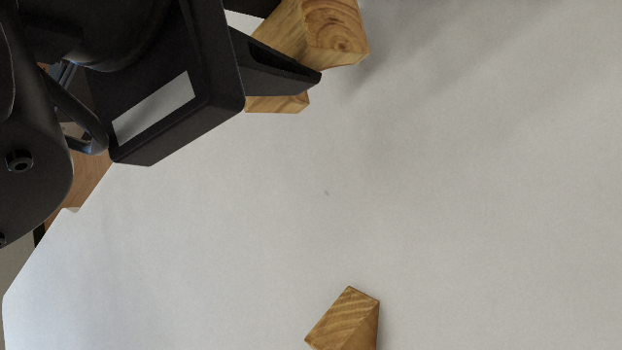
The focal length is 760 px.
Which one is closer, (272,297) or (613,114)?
(613,114)

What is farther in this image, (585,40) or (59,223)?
(59,223)

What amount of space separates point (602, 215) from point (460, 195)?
0.07 m

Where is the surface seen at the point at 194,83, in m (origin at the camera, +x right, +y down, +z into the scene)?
(-0.034, -0.027, 0.227)

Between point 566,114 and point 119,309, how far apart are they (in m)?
0.50

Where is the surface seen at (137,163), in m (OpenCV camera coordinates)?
(-0.057, -0.004, 0.253)

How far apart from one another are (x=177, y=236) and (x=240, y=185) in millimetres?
108

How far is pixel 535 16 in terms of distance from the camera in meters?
0.27

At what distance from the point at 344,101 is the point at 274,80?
0.09m

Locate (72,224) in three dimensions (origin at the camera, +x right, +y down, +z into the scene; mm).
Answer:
(-244, 50, 784)

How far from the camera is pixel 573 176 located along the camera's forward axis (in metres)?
0.26

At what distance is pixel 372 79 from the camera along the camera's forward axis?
0.35m

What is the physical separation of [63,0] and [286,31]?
11.6 cm

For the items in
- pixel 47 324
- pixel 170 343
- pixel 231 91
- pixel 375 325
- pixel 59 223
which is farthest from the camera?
pixel 47 324

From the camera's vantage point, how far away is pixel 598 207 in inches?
9.78

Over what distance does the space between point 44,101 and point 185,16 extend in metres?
0.09

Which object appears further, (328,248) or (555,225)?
(328,248)

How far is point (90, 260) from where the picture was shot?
2.400ft

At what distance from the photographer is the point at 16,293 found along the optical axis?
1.03 meters

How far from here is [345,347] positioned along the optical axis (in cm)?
34.1

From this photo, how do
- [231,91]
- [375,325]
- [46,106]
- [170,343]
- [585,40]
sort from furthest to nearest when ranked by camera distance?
[170,343] > [375,325] > [585,40] > [231,91] > [46,106]

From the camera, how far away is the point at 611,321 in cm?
24.5

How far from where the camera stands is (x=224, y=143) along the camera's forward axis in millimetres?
479
